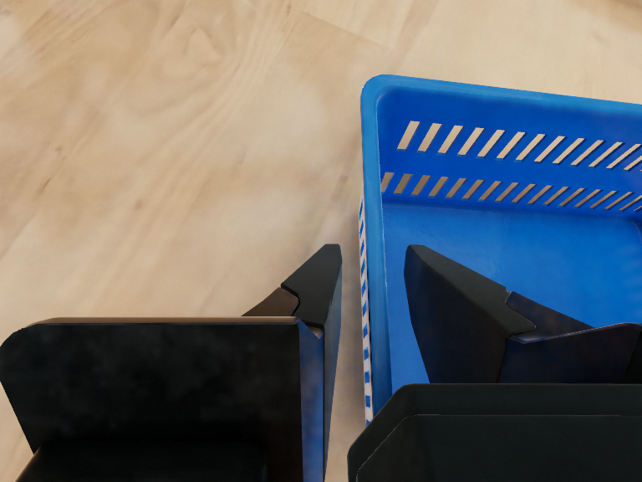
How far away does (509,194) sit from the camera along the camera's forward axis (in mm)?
159

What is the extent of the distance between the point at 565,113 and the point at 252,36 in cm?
13.2

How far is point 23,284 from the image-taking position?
0.438 feet

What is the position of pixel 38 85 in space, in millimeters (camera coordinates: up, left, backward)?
(60, 110, -158)

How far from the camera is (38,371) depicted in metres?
0.039

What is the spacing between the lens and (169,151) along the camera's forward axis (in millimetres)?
158

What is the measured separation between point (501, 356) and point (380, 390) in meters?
0.029

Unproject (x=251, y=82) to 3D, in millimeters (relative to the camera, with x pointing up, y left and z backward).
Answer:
(68, 30, -175)

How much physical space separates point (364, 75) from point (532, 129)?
85 millimetres

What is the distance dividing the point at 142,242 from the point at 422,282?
0.101 meters

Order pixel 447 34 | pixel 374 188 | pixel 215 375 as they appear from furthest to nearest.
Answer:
pixel 447 34
pixel 374 188
pixel 215 375

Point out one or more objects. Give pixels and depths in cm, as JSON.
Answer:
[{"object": "blue container", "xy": [544, 253], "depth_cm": 16.6}]

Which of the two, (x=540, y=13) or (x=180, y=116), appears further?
(x=540, y=13)

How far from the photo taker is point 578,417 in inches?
0.84

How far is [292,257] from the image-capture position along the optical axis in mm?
151

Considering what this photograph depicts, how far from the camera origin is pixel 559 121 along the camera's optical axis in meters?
0.124

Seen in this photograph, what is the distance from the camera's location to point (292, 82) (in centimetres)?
17.8

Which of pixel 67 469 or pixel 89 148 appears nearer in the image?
pixel 67 469
